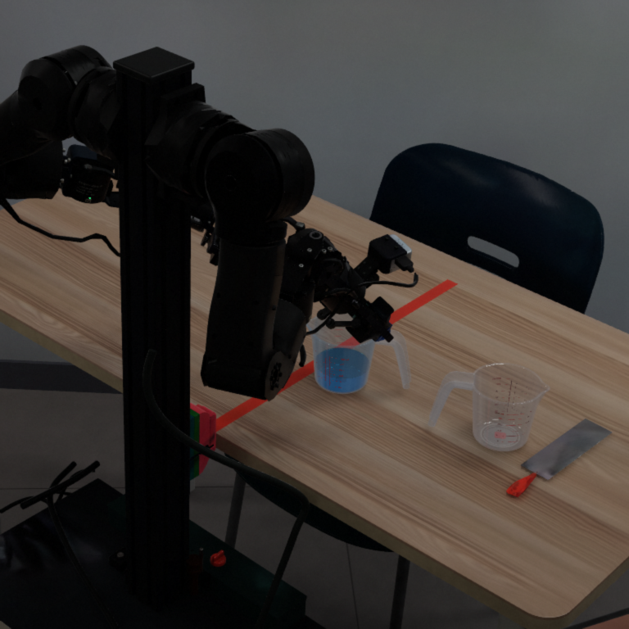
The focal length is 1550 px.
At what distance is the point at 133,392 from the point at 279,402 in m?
0.259

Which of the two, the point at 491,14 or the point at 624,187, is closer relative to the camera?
the point at 491,14

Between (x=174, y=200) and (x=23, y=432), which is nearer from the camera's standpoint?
(x=174, y=200)

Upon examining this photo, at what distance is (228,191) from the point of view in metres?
1.624

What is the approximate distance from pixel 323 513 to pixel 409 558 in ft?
1.855

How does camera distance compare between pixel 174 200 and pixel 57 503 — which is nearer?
pixel 174 200

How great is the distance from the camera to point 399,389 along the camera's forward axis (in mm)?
2139

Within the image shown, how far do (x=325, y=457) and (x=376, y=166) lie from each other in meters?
1.207

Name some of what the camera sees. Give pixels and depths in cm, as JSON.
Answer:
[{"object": "flat grey metal utensil", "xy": [555, 453], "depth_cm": 202.5}, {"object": "clear measuring cup", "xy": [504, 409], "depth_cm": 197.6}]

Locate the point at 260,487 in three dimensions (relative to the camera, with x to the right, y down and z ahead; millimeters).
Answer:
(-87, 278, 2483)

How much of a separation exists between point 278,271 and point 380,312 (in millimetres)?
307

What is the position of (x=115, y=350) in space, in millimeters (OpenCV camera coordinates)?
(-282, 50, 2189)

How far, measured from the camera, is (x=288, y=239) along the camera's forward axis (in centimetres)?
188.4

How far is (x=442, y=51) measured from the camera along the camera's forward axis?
2969 mm

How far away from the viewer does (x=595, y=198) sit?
3.132 meters

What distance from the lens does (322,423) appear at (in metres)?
2.064

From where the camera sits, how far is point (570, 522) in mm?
1910

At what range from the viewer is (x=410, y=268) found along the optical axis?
193.4 centimetres
